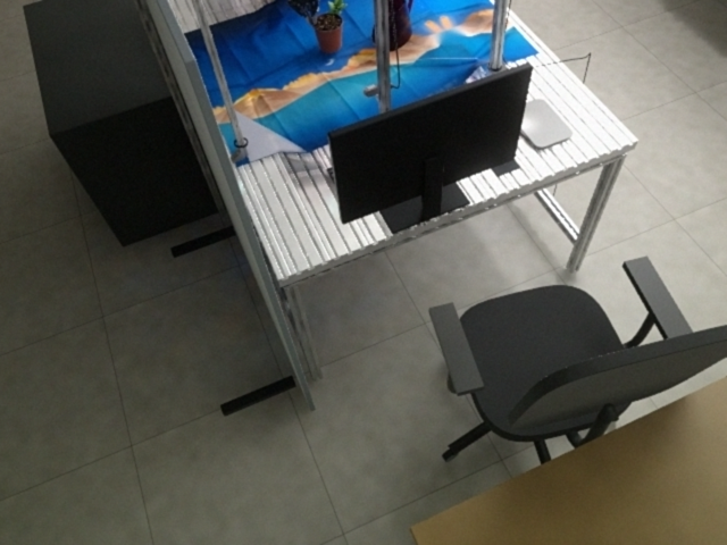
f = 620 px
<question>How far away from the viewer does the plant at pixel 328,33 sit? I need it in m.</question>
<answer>2.18 metres</answer>
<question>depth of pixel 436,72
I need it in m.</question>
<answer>2.19 metres</answer>
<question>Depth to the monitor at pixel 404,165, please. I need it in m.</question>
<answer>1.61 metres</answer>
